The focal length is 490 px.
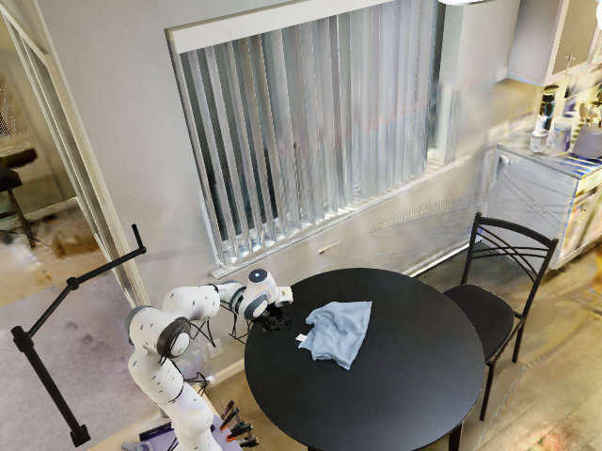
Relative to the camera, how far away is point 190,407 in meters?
1.52

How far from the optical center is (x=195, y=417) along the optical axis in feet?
4.91

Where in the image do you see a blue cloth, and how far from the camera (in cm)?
[344, 324], 234.1 cm

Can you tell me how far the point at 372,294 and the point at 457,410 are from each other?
28.54 inches

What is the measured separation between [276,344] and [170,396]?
867 millimetres

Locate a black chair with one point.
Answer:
(492, 321)

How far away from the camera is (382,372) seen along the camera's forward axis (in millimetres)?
2106

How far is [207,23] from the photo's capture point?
1.92 metres

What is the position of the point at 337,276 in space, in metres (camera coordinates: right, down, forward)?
(0.196, 0.277, 2.629)

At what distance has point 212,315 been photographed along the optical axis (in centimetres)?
152.2

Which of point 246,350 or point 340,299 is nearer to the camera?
point 246,350

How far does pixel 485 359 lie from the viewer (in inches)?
97.46

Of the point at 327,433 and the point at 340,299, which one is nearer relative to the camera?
the point at 327,433

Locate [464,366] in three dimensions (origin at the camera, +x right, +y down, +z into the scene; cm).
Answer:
(70.3, 60.9, 209.5)

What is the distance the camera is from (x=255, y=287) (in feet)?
5.57

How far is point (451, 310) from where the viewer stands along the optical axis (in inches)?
93.06

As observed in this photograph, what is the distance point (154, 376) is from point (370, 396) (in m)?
0.98

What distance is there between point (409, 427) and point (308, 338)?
60.8 centimetres
